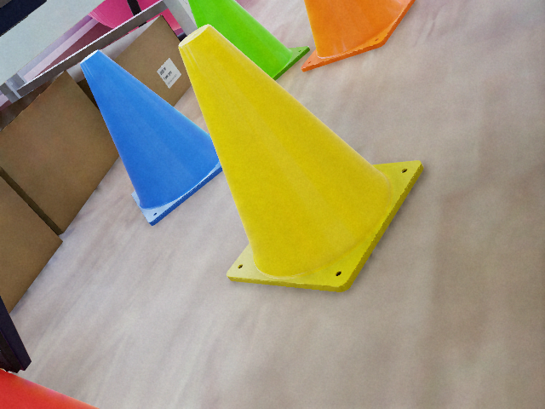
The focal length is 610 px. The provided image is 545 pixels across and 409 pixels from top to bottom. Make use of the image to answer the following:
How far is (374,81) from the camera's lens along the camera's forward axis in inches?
25.16

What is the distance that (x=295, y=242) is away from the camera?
422 mm

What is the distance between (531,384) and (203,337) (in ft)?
0.795

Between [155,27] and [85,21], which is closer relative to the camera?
[155,27]

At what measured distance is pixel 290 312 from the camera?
1.362 feet

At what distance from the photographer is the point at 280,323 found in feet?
1.352

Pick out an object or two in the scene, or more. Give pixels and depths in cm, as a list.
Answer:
- yellow cone (289, 219): 41.7 cm
- blue cone (162, 156): 66.9 cm

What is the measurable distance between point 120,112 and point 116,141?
0.039 metres

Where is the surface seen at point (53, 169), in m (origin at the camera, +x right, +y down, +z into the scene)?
(-0.305, -0.048, 0.848)

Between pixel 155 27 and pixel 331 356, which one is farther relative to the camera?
pixel 155 27

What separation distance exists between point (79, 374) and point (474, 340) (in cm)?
33.9

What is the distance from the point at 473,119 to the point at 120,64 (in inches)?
25.08

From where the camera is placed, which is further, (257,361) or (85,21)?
(85,21)

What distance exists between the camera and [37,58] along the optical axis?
1.457 metres

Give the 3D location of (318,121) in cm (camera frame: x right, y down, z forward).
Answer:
(3.2, -5.9, 43.1)

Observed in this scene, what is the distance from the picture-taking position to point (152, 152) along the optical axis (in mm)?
668

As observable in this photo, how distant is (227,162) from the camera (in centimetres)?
42.1

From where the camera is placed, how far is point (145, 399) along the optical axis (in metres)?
0.431
